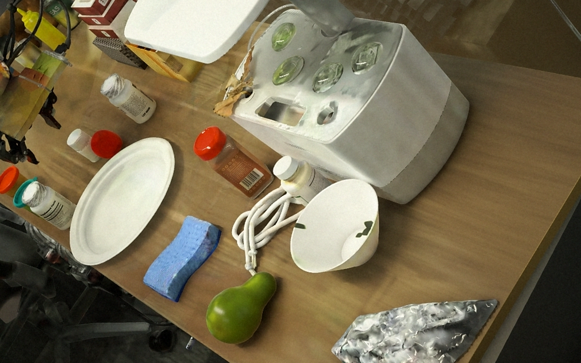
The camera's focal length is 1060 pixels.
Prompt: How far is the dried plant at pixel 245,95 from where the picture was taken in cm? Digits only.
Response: 128

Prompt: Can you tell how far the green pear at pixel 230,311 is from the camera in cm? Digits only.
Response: 121

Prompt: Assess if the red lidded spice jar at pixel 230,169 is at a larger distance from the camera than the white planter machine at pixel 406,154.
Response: yes

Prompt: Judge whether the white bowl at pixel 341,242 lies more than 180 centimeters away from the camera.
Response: no

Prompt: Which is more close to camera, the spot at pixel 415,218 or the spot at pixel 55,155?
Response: spot at pixel 415,218

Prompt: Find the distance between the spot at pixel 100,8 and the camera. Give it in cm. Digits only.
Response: 175

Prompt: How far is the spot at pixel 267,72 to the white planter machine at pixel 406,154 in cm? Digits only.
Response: 21

